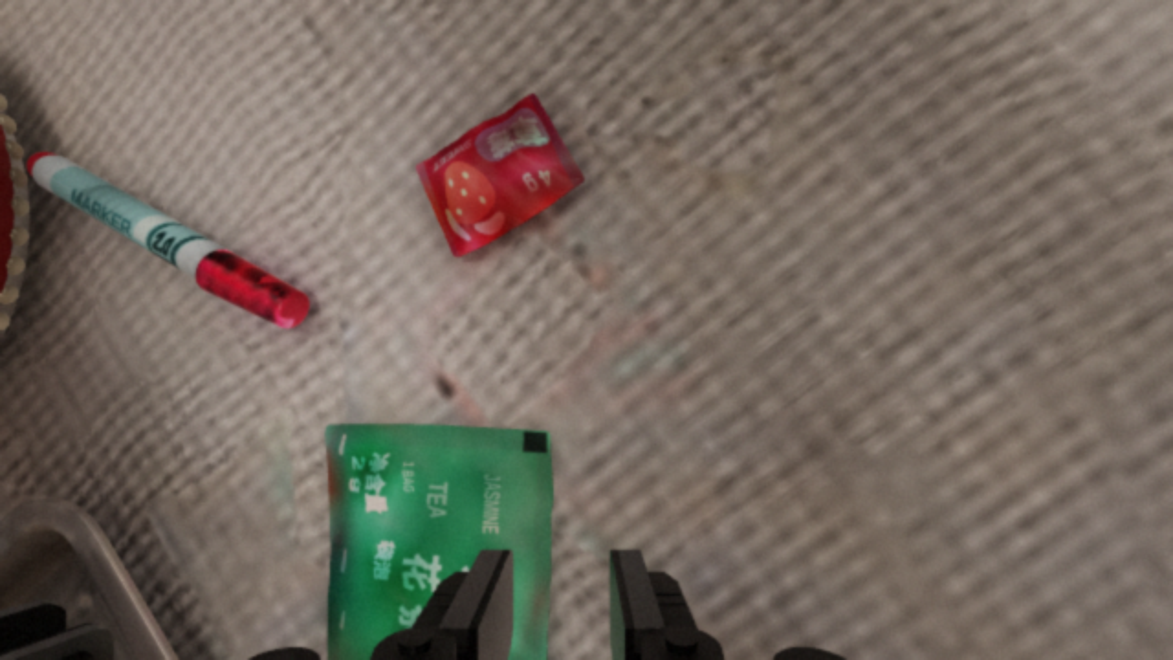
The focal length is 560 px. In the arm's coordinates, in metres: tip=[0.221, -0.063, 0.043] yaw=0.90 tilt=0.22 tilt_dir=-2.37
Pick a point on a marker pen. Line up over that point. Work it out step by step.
Marker pen: pixel (182, 241)
Spot straight below the gripper: (617, 507)
Offset right in the picture ≈ -0.174 m
Offset up in the picture ≈ 0.098 m
Picture right, in the arm's axes = (cos(yaw), sin(yaw)) = (cos(0.90), sin(0.90)) = (0.622, 0.783)
Picture up, in the arm's axes = (-sin(yaw), cos(yaw)) = (-0.783, 0.622)
Move = offset right · picture right + offset up · picture up = -0.174 · (0.622, 0.783) + 0.098 · (-0.783, 0.622) = (-0.185, -0.075) m
Target = tip + move = (0.221, -0.063) + (-0.185, -0.075) = (0.036, -0.138) m
Distance to move = √((-0.185)² + (-0.075)²) = 0.200 m
Lined up before moving (within 0.02 m)? 0.200 ≥ 0.02, so no
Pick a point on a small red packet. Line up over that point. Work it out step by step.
Small red packet: pixel (482, 175)
Spot straight below the gripper: (617, 507)
Offset right in the picture ≈ -0.048 m
Offset up in the picture ≈ 0.118 m
Picture right, in the arm's axes = (cos(yaw), sin(yaw)) = (cos(0.90), sin(0.90)) = (0.622, 0.783)
Picture up, in the arm's axes = (-sin(yaw), cos(yaw)) = (-0.783, 0.622)
Move = offset right · picture right + offset up · picture up = -0.048 · (0.622, 0.783) + 0.118 · (-0.783, 0.622) = (-0.122, 0.036) m
Target = tip + move = (0.221, -0.063) + (-0.122, 0.036) = (0.099, -0.027) m
Distance to move = √((-0.122)² + 0.036²) = 0.127 m
Lined up before moving (within 0.02 m)? 0.127 ≥ 0.02, so no
